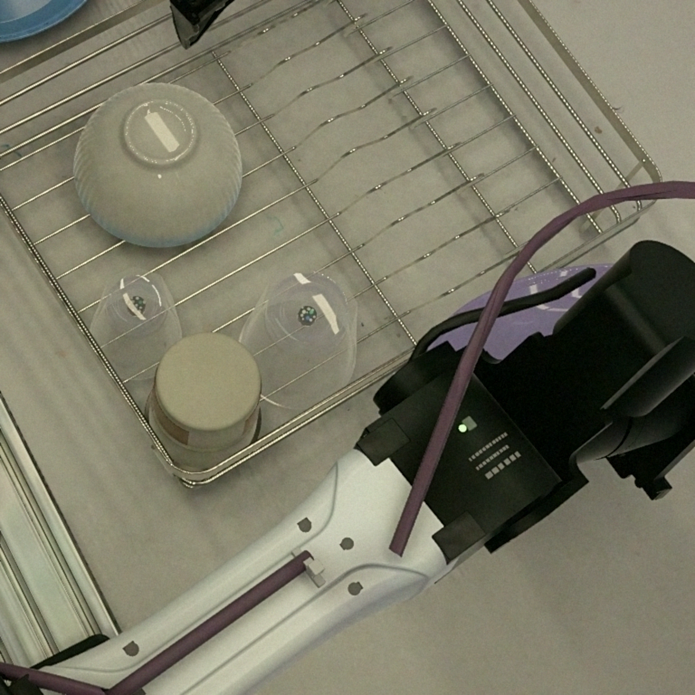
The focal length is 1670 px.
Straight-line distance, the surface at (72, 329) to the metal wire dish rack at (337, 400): 21 centimetres.
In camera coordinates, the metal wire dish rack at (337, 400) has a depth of 107 centimetres.
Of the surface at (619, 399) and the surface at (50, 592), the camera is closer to the surface at (619, 399).
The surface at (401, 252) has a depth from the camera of 122 centimetres.
